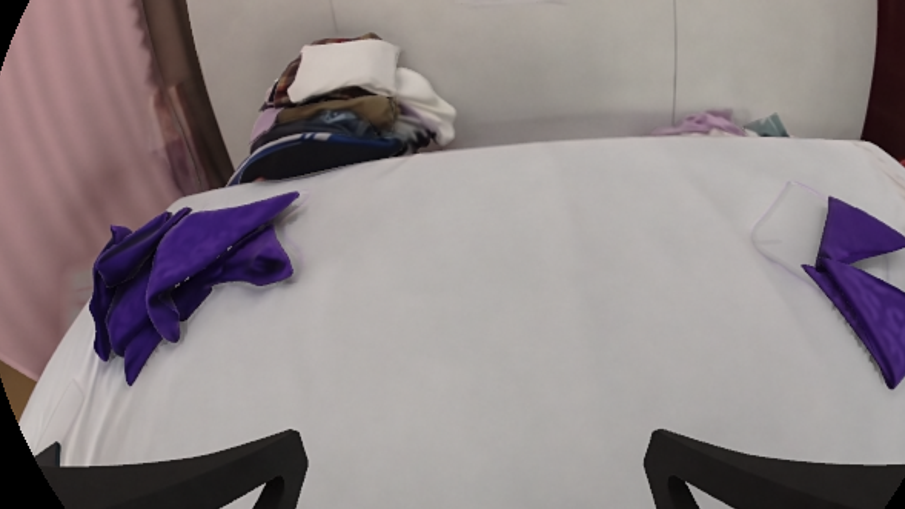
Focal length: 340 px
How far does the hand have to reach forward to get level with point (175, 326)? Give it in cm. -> Only counting the approach direction, point (175, 326) is forward of the fingertip plane by 19.0 cm.
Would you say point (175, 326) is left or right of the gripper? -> The lateral correction needed for point (175, 326) is to the left.
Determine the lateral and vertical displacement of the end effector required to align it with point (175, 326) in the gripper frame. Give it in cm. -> To line the gripper up with point (175, 326) in its own frame, it should move 33.8 cm to the left and 6.9 cm down.
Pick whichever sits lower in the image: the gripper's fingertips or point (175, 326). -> The gripper's fingertips are lower in the image.
